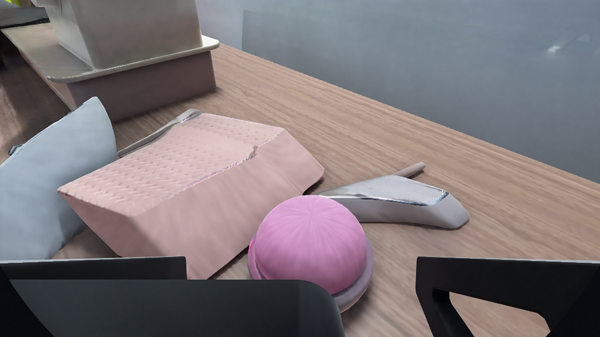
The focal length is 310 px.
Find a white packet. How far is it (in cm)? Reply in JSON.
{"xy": [392, 192], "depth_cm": 21.2}
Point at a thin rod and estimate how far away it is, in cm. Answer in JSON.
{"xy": [406, 172], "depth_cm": 24.8}
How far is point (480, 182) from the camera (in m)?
0.25
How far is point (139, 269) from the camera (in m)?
0.09
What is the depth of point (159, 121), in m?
0.33
